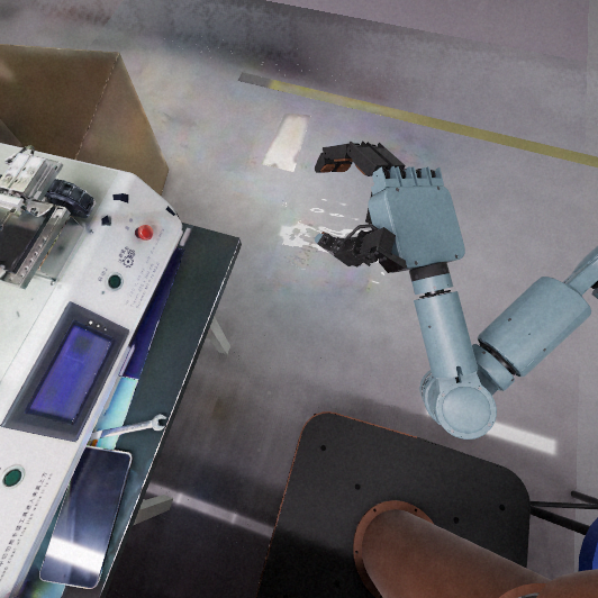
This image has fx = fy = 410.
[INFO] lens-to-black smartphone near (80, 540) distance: 0.502 m
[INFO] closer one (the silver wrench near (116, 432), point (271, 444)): the silver wrench near (116, 432)
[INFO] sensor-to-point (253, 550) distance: 1.136 m
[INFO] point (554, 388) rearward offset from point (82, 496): 0.785 m
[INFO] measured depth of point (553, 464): 1.226 m
